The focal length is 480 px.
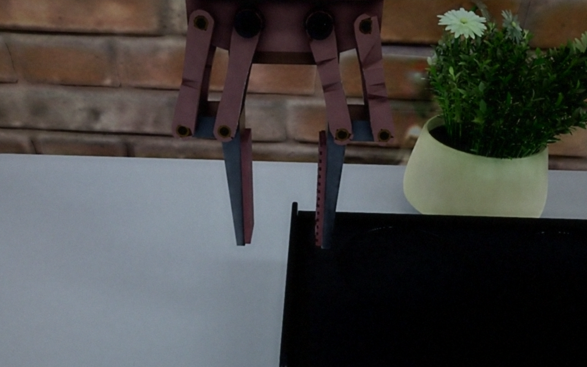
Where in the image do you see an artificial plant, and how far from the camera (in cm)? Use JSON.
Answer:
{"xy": [455, 170], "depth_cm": 41.1}

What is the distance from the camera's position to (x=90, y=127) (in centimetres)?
58.7

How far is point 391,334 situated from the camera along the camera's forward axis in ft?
0.782

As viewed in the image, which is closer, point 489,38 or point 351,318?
point 351,318

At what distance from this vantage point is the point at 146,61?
539 mm

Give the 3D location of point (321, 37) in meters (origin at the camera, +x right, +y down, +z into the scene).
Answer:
(0.011, -0.057, 0.190)

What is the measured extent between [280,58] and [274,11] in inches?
0.73

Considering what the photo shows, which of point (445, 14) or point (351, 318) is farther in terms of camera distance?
point (445, 14)

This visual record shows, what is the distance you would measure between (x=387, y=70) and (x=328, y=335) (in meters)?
0.352

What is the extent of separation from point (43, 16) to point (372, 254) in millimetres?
457

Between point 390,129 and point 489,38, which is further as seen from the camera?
point 489,38

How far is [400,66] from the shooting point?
513 millimetres

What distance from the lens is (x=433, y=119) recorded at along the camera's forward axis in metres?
0.471

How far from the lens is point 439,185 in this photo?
1.386ft

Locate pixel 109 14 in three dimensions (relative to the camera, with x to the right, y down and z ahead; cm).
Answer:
(-19.8, -18.2, 51.8)

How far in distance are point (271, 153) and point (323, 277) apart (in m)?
0.322

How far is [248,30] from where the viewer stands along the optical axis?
0.613 feet

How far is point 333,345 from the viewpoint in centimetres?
23.2
